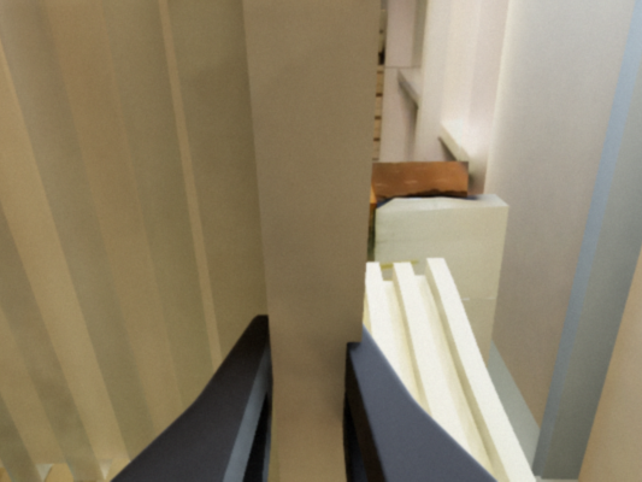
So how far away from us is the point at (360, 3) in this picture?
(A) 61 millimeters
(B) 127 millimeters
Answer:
(A)
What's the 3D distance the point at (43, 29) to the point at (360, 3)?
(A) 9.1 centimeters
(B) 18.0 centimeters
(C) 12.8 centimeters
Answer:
(C)
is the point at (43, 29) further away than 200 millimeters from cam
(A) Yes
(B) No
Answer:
(B)
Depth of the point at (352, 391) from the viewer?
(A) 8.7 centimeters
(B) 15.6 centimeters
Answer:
(A)
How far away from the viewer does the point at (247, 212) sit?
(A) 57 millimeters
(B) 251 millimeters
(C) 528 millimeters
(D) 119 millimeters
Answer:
(D)
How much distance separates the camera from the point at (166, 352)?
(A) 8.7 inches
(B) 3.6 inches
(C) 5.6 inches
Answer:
(A)
